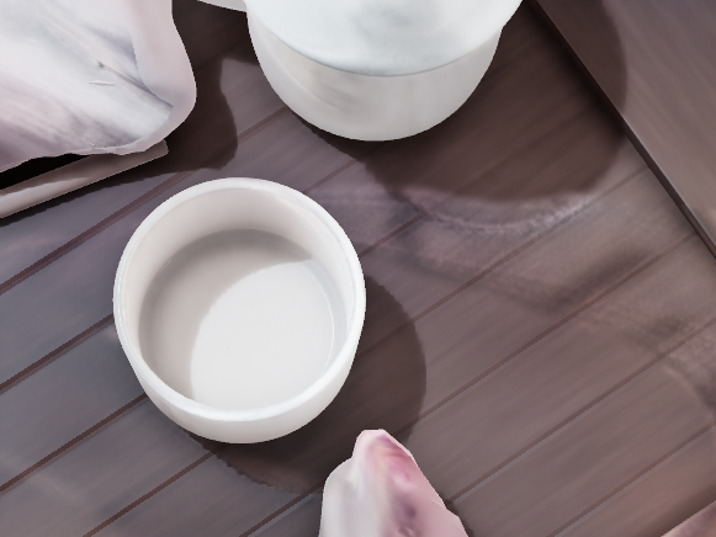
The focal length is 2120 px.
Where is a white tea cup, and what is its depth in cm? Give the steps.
Pixel: (261, 304)
Edges: (186, 189), (299, 427)
Size in pixels = √((299 − 186)² + (427 − 189)²) = 263 px
Real size ≈ 8.2 cm
Depth = focal length × real size / size in pixels = 2120 × 8.2 / 263 = 66.1 cm
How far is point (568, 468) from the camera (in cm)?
69.7
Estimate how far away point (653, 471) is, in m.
0.699
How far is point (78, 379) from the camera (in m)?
0.689
